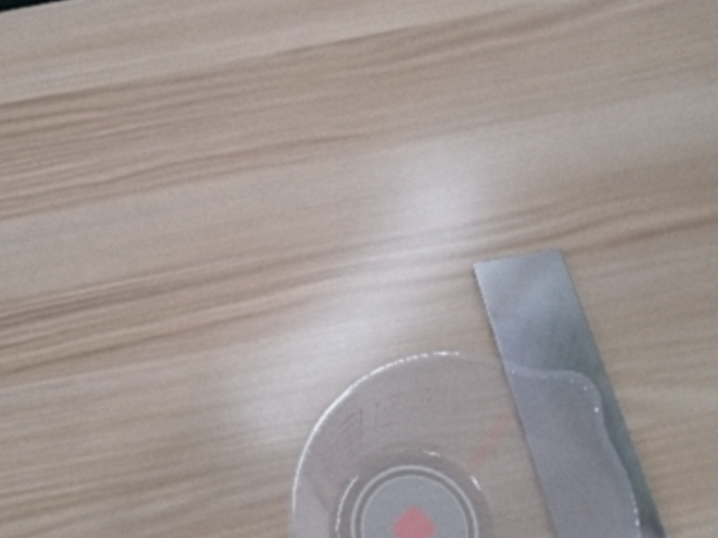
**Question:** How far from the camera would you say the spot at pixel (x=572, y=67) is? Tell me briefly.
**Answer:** Looks like 351 mm.

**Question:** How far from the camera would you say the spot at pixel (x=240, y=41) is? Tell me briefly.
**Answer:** Looks like 351 mm.

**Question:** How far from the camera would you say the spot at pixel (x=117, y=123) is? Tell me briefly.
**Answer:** Looks like 318 mm.

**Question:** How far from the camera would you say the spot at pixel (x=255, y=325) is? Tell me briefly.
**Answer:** Looks like 263 mm.

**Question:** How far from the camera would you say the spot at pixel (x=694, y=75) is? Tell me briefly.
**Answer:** Looks like 351 mm.

